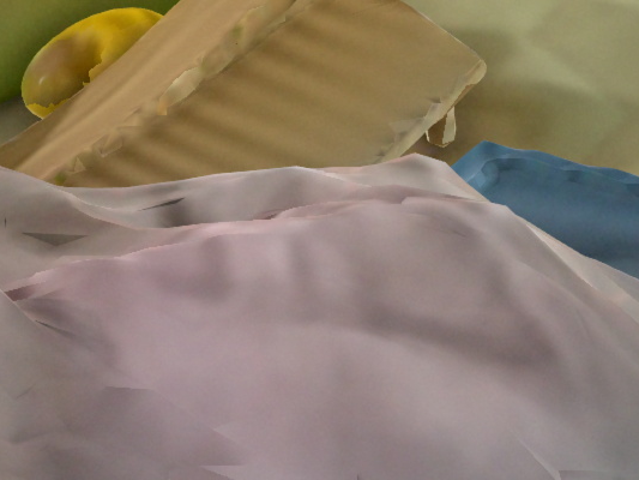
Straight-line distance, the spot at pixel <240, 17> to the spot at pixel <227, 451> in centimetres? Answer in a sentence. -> The distance of the spot at pixel <240, 17> from the spot at pixel <227, 451> is about 31 centimetres.
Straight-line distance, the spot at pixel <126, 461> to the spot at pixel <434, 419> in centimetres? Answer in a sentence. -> The distance of the spot at pixel <126, 461> from the spot at pixel <434, 419> is about 5 centimetres.
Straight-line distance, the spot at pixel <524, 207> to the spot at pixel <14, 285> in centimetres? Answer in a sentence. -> The distance of the spot at pixel <524, 207> from the spot at pixel <14, 285> is about 19 centimetres.
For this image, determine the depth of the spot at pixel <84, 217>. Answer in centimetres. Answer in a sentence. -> From where the picture was taken, the spot at pixel <84, 217> is about 53 centimetres away.
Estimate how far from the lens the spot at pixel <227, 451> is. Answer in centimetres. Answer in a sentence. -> In camera coordinates, the spot at pixel <227, 451> has a depth of 43 centimetres.
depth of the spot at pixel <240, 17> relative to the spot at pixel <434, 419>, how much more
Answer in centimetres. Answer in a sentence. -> Along the optical axis, the spot at pixel <240, 17> is offset behind the spot at pixel <434, 419> by 28 centimetres.
